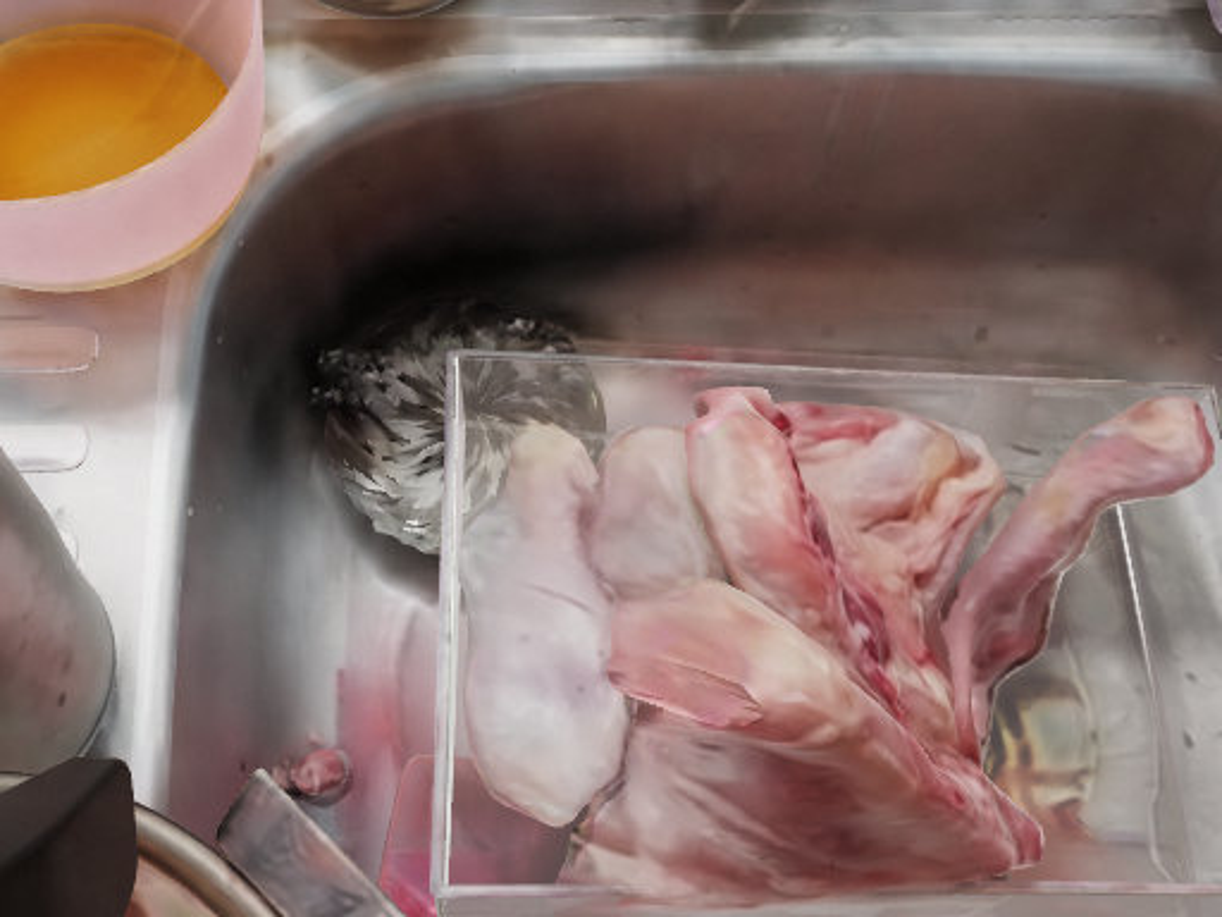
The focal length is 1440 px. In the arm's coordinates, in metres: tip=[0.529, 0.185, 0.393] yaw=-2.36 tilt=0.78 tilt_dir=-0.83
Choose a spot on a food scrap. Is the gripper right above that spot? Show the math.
Food scrap: pixel (316, 779)
Where the gripper would land: below the picture
Error right in the picture ≈ -0.081 m
Error up in the picture ≈ 0.090 m
Picture right, in the arm's axes = (cos(yaw), sin(yaw)) = (cos(-2.36), sin(-2.36)) = (-0.710, -0.704)
Picture up, in the arm's axes = (-sin(yaw), cos(yaw)) = (0.704, -0.710)
Move = error right × picture right + error up × picture up = -0.081 × (-0.710, -0.704) + 0.090 × (0.704, -0.710) = (0.121, -0.007) m
Target = tip + move = (0.529, 0.185) + (0.121, -0.007) = (0.650, 0.178) m
Distance to move = √(0.121² + (-0.007)²) = 0.121 m
Lined up (within 0.02 m)? 0.121 ≥ 0.02, so no
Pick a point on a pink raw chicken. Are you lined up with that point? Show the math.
Pink raw chicken: pixel (795, 602)
Where the gripper would land: below the picture
Error right in the picture ≈ 0.059 m
Error up in the picture ≈ 0.119 m
Picture right, in the arm's axes = (cos(yaw), sin(yaw)) = (cos(-2.36), sin(-2.36)) = (-0.710, -0.704)
Picture up, in the arm's axes = (-sin(yaw), cos(yaw)) = (0.704, -0.710)
Move = error right × picture right + error up × picture up = 0.059 × (-0.710, -0.704) + 0.119 × (0.704, -0.710) = (0.042, -0.126) m
Target = tip + move = (0.529, 0.185) + (0.042, -0.126) = (0.571, 0.059) m
Distance to move = √(0.042² + (-0.126)²) = 0.133 m
Lined up (within 0.02 m)? 0.133 ≥ 0.02, so no
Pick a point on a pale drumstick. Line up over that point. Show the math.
Pale drumstick: pixel (554, 634)
Where the gripper would land: below the picture
Error right in the picture ≈ -0.006 m
Error up in the picture ≈ 0.119 m
Picture right, in the arm's axes = (cos(yaw), sin(yaw)) = (cos(-2.36), sin(-2.36)) = (-0.710, -0.704)
Picture up, in the arm's axes = (-sin(yaw), cos(yaw)) = (0.704, -0.710)
Move = error right × picture right + error up × picture up = -0.006 × (-0.710, -0.704) + 0.119 × (0.704, -0.710) = (0.088, -0.080) m
Target = tip + move = (0.529, 0.185) + (0.088, -0.080) = (0.617, 0.105) m
Distance to move = √(0.088² + (-0.080)²) = 0.119 m
Lined up already (within 0.02 m)? 0.119 ≥ 0.02, so no
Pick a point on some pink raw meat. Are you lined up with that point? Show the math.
Pink raw meat: pixel (1013, 612)
Where the gripper would land: below the picture
Error right in the picture ≈ 0.154 m
Error up in the picture ≈ 0.155 m
Picture right, in the arm's axes = (cos(yaw), sin(yaw)) = (cos(-2.36), sin(-2.36)) = (-0.710, -0.704)
Picture up, in the arm's axes = (-sin(yaw), cos(yaw)) = (0.704, -0.710)
Move = error right × picture right + error up × picture up = 0.154 × (-0.710, -0.704) + 0.155 × (0.704, -0.710) = (0.000, -0.218) m
Target = tip + move = (0.529, 0.185) + (0.000, -0.218) = (0.529, -0.033) m
Distance to move = √(0.000² + (-0.218)²) = 0.218 m
Lined up (within 0.02 m)? 0.218 ≥ 0.02, so no
